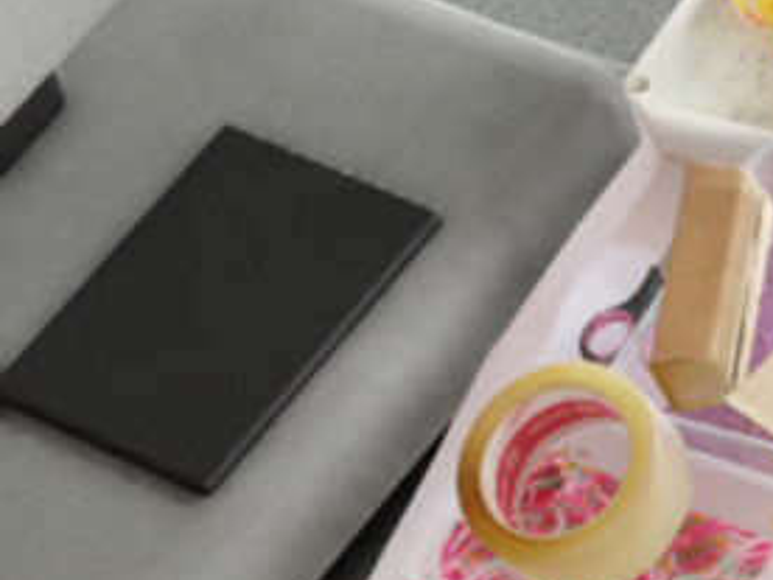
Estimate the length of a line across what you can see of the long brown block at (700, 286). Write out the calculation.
True size ~ 4.8 cm
Endpoints: (664, 280), (758, 297)
Apparent size = sqrt((758 - 664)**2 + (297 - 280)**2) = 96 px
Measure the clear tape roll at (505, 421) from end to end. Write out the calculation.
True size ~ 11.1 cm
Endpoints: (492, 397), (655, 560)
Apparent size = sqrt((655 - 492)**2 + (560 - 397)**2) = 231 px
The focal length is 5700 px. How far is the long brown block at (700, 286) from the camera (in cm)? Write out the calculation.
Depth = focal length * true size / apparent size = 5700 * 4.8 / 96 = 285.0 cm
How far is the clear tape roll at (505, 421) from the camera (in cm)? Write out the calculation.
Depth = focal length * true size / apparent size = 5700 * 11.1 / 231 = 273.9 cm
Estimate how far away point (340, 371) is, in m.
2.875
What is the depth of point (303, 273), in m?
2.913
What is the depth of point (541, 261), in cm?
294.8
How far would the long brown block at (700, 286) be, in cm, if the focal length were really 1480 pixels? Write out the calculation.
Depth = focal length * true size / apparent size = 1480 * 4.8 / 96 = 74.0 cm
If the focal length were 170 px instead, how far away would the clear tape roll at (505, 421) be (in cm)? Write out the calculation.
Depth = focal length * true size / apparent size = 170 * 11.1 / 231 = 8.2 cm
